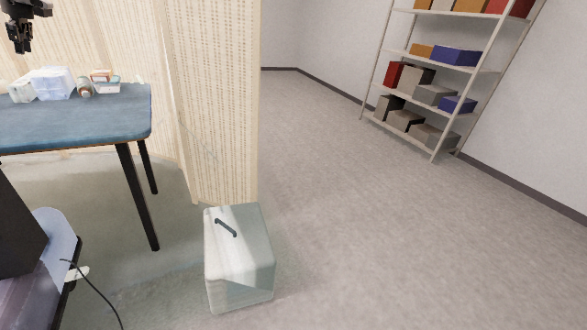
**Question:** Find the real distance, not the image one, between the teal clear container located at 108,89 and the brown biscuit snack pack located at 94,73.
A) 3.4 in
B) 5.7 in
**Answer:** A

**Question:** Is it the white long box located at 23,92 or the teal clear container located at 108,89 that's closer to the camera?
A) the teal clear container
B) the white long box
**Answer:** B

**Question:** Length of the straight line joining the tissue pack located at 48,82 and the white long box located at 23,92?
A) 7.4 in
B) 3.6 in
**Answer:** B

